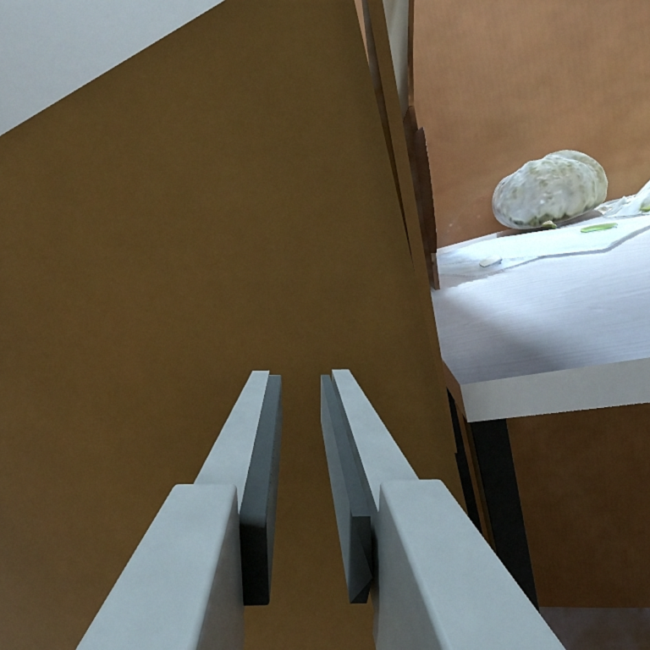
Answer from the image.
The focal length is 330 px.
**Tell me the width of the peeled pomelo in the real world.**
8 centimeters

